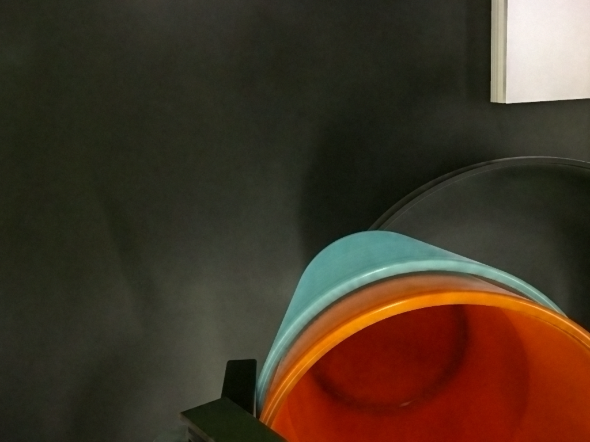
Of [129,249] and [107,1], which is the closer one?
[107,1]

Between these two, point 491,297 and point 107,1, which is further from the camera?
point 107,1

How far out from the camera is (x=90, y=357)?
12.70 inches

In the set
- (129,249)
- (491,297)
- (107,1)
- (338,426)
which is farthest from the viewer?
(129,249)

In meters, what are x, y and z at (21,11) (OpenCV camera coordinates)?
(-0.120, -0.092, 0.287)

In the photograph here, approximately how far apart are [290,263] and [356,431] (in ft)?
0.433

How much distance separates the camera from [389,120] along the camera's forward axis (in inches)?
12.06

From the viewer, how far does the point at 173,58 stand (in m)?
0.295

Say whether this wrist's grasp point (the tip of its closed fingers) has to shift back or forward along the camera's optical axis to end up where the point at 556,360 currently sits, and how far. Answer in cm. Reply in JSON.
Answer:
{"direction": "back", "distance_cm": 2.2}

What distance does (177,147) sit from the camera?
0.303 meters

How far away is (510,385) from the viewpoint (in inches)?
6.91

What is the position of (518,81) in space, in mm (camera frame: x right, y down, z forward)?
(97, -61, 286)

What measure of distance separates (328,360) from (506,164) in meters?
0.104

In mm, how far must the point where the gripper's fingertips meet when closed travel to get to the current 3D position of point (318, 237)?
152

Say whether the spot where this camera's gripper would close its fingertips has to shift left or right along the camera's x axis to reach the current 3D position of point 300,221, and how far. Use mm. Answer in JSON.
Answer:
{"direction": "left", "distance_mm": 26}

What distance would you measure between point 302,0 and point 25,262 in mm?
178

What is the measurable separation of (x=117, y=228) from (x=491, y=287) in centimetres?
22.0

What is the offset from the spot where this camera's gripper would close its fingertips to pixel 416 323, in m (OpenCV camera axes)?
(0.009, -0.009, 0.033)

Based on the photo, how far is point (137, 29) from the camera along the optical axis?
0.291 meters

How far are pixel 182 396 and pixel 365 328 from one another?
0.524ft

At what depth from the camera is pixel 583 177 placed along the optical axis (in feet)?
0.896

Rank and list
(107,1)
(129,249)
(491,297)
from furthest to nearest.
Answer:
(129,249), (107,1), (491,297)

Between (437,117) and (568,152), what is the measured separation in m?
0.067

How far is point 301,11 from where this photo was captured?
29.4 centimetres

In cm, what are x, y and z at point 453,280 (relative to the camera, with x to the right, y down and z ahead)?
(3.1, 1.2, 13.0)

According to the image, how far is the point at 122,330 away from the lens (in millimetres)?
321

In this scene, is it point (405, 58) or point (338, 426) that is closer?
point (338, 426)
